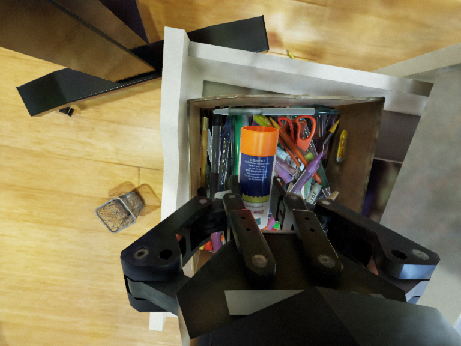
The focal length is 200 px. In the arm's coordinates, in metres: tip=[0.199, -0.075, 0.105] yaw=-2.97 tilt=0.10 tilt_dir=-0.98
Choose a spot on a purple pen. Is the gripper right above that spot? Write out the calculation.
Purple pen: at (315, 165)
Going straight down, the gripper lands at: (244, 162)
Offset right in the image ≈ 0.088 m
Offset up in the image ≈ 0.003 m
Image right, in the arm's axes = (cos(yaw), sin(yaw)) = (cos(-2.97), sin(-2.97)) = (-0.985, -0.171)
Image up, in the arm's axes = (-sin(yaw), cos(yaw)) = (0.171, -0.985)
Move = offset right × image right + offset up × image up = 0.088 × (-0.985, -0.171) + 0.003 × (0.171, -0.985) = (-0.086, -0.018) m
New position = tip + move = (0.199, -0.075) + (-0.086, -0.018) = (0.113, -0.093) m
Length of the move = √((-0.086)² + (-0.018)²) = 0.088 m
Lined up (within 0.02 m)? 0.088 ≥ 0.02, so no
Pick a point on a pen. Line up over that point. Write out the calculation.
Pen: at (245, 110)
Going straight down, the gripper lands at: (244, 162)
Offset right in the image ≈ -0.004 m
Offset up in the image ≈ 0.065 m
Image right, in the arm's axes = (cos(yaw), sin(yaw)) = (cos(-2.97), sin(-2.97)) = (-0.985, -0.171)
Image up, in the arm's axes = (-sin(yaw), cos(yaw)) = (0.171, -0.985)
Move = offset right × image right + offset up × image up = -0.004 × (-0.985, -0.171) + 0.065 × (0.171, -0.985) = (0.015, -0.063) m
New position = tip + move = (0.199, -0.075) + (0.015, -0.063) = (0.214, -0.138) m
Length of the move = √(0.015² + (-0.063)²) = 0.065 m
Lined up already (within 0.02 m)? 0.065 ≥ 0.02, so no
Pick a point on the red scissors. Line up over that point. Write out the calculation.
Red scissors: at (302, 142)
Going straight down, the gripper lands at: (244, 162)
Offset right in the image ≈ 0.073 m
Offset up in the image ≈ 0.030 m
Image right, in the arm's axes = (cos(yaw), sin(yaw)) = (cos(-2.97), sin(-2.97)) = (-0.985, -0.171)
Image up, in the arm's axes = (-sin(yaw), cos(yaw)) = (0.171, -0.985)
Move = offset right × image right + offset up × image up = 0.073 × (-0.985, -0.171) + 0.030 × (0.171, -0.985) = (-0.067, -0.042) m
New position = tip + move = (0.199, -0.075) + (-0.067, -0.042) = (0.132, -0.117) m
Length of the move = √((-0.067)² + (-0.042)²) = 0.079 m
Lined up already (within 0.02 m)? 0.079 ≥ 0.02, so no
